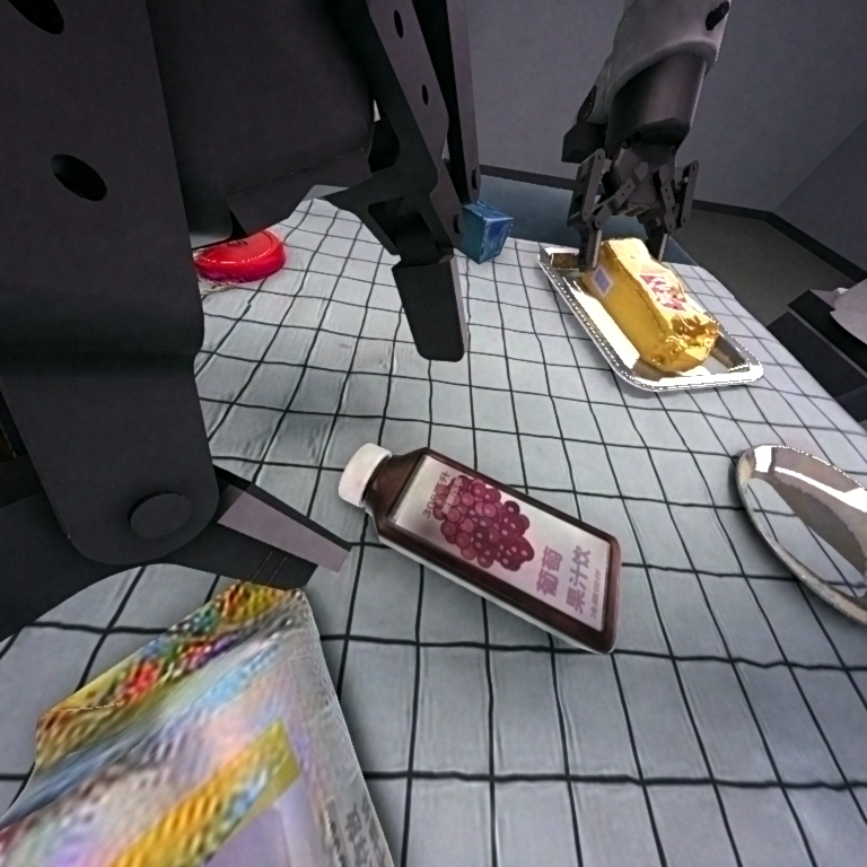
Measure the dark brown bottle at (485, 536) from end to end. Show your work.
Real size ≈ 13.7 cm
Opposite edges: (369, 478), (619, 603)
Size in pixels = √((619 - 369)² + (603 - 478)²) = 280 px
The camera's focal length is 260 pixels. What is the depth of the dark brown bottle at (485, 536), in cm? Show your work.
Depth = focal length × real size / size in pixels = 260 × 13.7 / 280 = 12.7 cm
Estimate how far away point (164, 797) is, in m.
0.08
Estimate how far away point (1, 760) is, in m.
0.10
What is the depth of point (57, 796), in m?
0.08
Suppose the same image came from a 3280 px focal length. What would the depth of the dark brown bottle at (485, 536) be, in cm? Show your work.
Depth = focal length × real size / size in pixels = 3280 × 13.7 / 280 = 160.5 cm
